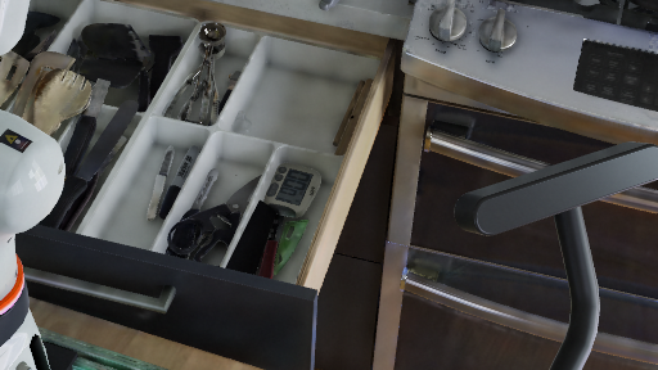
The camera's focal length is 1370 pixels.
From the viewpoint of this photo, the point at (x=303, y=215) is 1.82 metres away.
From the viewpoint of this photo, the thin wooden rod at pixel (x=363, y=82) is 2.01 metres away.
From the viewpoint of this photo, the range knob at pixel (x=450, y=18) is 1.81 metres away.
